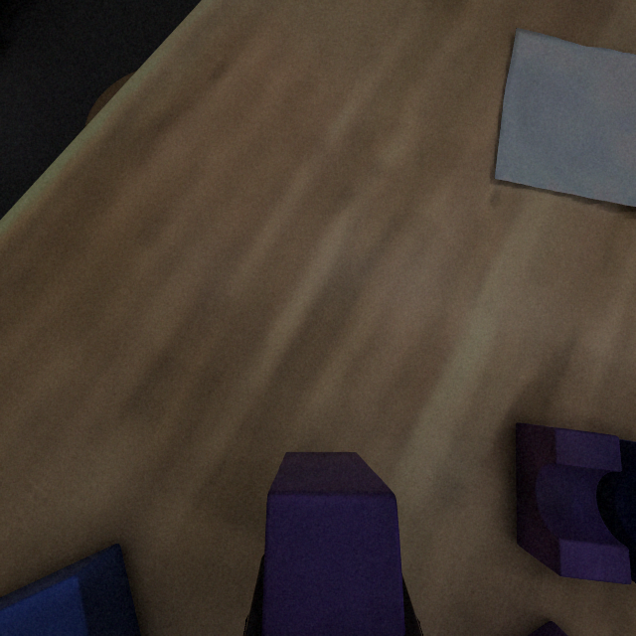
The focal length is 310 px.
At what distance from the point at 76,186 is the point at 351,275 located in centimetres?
23.9

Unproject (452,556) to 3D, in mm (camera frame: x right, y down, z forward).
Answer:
(86, 154, 201)

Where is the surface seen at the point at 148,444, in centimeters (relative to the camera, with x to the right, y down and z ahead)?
(-11.6, 8.7, 21.3)

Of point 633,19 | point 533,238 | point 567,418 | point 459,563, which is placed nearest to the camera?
point 459,563

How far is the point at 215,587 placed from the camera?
19.5 cm

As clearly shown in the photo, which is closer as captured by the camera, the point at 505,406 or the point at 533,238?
the point at 505,406

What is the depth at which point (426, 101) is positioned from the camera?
0.284 metres

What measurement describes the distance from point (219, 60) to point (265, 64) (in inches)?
1.72

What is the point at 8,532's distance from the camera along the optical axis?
0.656ft

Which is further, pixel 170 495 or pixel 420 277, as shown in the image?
pixel 420 277

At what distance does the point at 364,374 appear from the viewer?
22.7cm

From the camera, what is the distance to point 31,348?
22.7cm

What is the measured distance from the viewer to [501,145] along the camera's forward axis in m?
0.269

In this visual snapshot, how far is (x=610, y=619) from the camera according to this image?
0.194 m

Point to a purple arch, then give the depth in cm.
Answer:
(563, 542), 17.0 cm

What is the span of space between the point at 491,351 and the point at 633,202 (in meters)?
0.175

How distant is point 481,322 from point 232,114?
0.275m

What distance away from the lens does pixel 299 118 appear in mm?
277

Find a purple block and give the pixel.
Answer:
[339, 512]
